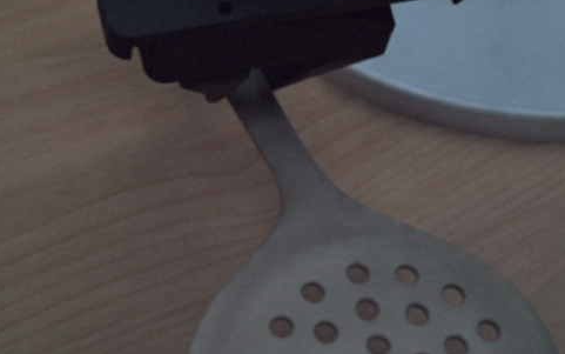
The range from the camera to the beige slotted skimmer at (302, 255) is 436 mm.
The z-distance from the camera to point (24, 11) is 666 mm.
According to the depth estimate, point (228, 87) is 481 mm from the camera.
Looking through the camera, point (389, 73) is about 618 mm away.
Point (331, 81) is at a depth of 623 mm.
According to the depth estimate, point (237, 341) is 420 mm from the camera.
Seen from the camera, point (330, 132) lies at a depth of 597 mm.
